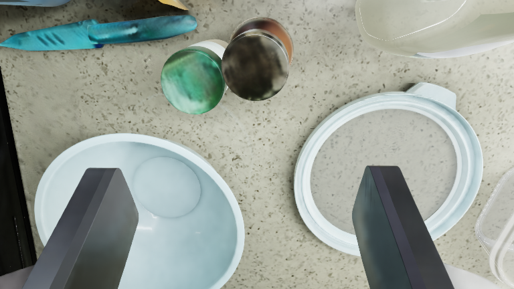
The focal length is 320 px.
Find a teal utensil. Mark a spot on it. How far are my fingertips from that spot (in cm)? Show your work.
Where the fingertips would meet: pixel (245, 178), depth ≈ 8.9 cm
Teal utensil: pixel (121, 29), depth ≈ 28.9 cm
Forward = object depth - fingertip depth = 28.9 - 8.9 = 20.0 cm
Right of the fingertips ≈ -11.8 cm
Down from the fingertips ≈ -11.2 cm
Straight-line distance = √(forward² + right² + down²) = √(20.0² + (-11.8)² + (-11.2)²) = 25.8 cm
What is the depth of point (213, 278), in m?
0.31
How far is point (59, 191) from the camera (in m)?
0.29
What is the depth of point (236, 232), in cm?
28.3
